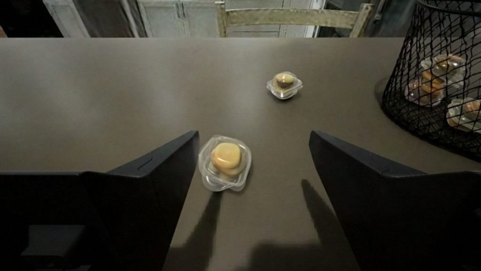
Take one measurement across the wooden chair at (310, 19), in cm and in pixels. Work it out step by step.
Physical span ~ 43.9 cm
Endpoints: (217, 19), (368, 19)
Apparent span = 368 - 217 = 151 px
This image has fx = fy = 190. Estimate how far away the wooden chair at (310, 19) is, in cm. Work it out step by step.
Distance = focal length * physical span / apparent span = 190 * 43.9 / 151 = 55.2 cm
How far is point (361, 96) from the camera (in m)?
0.264
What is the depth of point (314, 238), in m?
0.131
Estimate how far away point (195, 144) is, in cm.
10.4
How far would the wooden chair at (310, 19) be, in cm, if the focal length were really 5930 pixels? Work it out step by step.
Distance = focal length * physical span / apparent span = 5930 * 43.9 / 151 = 1724.0 cm
